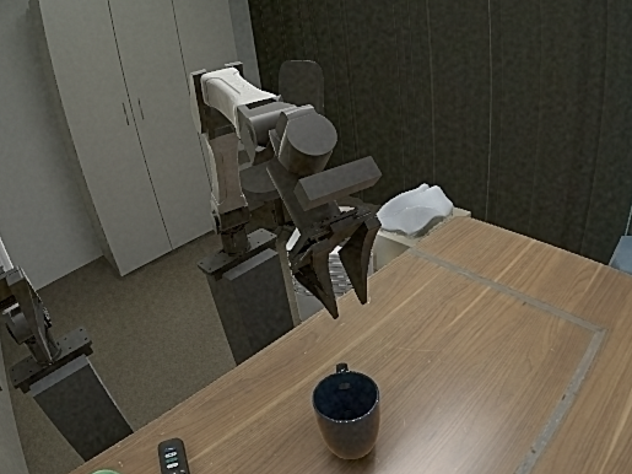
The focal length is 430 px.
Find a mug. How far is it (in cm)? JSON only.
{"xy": [347, 408], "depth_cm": 57.9}
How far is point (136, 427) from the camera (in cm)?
161.2
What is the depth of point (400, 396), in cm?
62.4
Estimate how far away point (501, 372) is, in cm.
63.1
